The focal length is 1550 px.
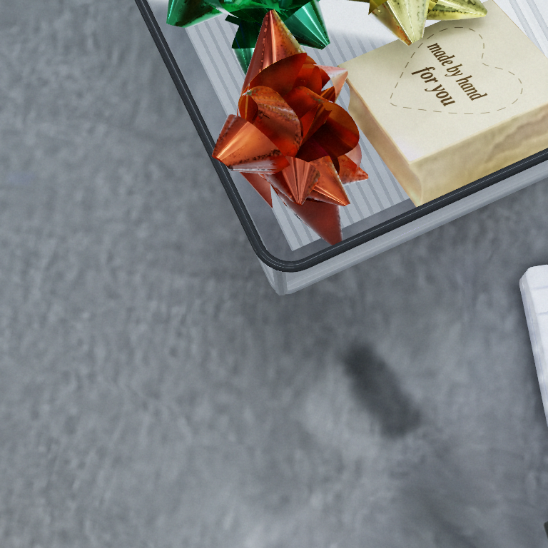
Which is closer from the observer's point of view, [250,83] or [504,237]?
[250,83]

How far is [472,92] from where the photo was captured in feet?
1.38

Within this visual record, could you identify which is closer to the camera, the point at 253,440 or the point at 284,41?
the point at 284,41

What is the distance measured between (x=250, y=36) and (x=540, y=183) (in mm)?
96

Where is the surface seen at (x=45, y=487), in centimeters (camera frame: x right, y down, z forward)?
(-6.4, 6.0, 43.6)

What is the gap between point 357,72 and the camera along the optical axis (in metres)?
0.44

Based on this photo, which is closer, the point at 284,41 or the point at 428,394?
the point at 284,41

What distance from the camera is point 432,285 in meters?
0.45

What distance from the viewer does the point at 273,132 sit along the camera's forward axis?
1.298ft

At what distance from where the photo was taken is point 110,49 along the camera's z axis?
46.4 cm

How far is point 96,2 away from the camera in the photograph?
46.7 cm

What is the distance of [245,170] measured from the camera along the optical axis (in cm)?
39.5

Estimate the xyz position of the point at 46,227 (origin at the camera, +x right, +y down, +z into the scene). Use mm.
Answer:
(-66, -14, 452)

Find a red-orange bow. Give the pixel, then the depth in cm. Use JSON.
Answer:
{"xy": [311, 132], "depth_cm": 42.8}

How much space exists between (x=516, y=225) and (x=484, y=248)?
0.039 feet

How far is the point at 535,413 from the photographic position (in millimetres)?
442

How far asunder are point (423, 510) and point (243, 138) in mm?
118

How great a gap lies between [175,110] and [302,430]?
0.335 feet
